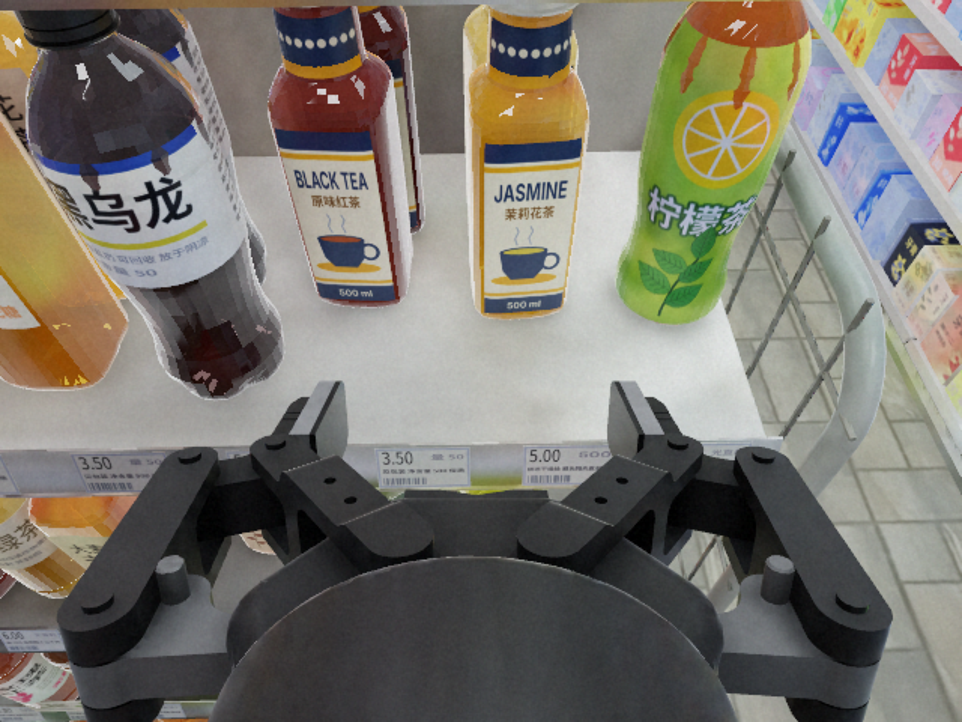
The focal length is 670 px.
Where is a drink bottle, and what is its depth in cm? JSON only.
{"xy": [738, 110], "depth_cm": 28.9}
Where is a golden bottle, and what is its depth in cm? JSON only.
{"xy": [532, 166], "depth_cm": 31.7}
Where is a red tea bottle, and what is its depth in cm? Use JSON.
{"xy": [367, 194], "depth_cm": 34.2}
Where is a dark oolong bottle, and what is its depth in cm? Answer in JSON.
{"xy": [127, 106], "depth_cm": 24.5}
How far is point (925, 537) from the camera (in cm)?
164.9
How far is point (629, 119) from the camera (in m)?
0.497
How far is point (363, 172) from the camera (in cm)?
33.2
